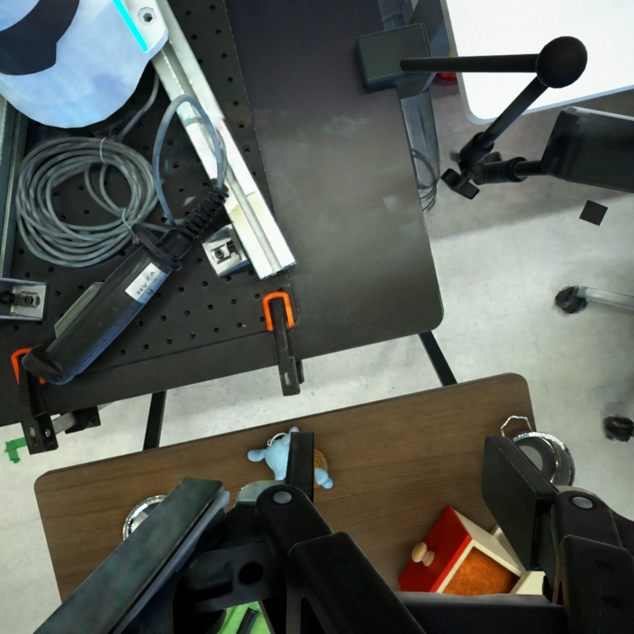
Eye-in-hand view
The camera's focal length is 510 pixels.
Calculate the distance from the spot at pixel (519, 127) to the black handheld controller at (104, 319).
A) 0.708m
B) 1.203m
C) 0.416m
B)
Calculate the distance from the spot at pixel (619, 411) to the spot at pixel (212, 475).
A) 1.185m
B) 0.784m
A)
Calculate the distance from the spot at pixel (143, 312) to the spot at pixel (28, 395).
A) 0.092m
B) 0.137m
B)
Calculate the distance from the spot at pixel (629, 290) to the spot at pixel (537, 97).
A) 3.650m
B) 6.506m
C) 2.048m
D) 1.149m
D)
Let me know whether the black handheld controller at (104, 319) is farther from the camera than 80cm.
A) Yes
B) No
B)
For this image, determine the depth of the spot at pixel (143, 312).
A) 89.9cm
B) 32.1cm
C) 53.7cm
C)
